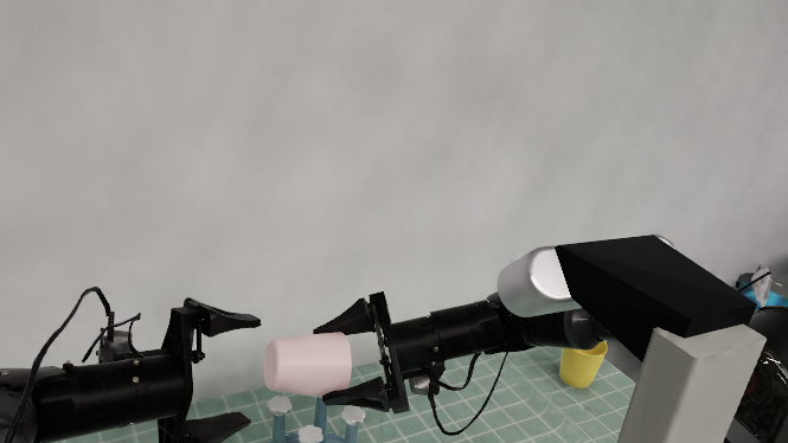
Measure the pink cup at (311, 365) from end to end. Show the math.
True size ≈ 9.9 cm
Edge pixels: (264, 369), (351, 362)
Size in pixels = √((351 − 264)² + (369 − 362)²) = 87 px
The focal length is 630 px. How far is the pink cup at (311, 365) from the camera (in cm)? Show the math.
Distance = focal length × true size / size in pixels = 630 × 9.9 / 87 = 71.7 cm
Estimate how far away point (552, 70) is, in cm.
102.3
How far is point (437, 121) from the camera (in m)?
0.972
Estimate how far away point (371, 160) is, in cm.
95.3
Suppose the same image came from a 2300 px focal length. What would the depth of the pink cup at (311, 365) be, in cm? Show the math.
Distance = focal length × true size / size in pixels = 2300 × 9.9 / 87 = 261.7 cm
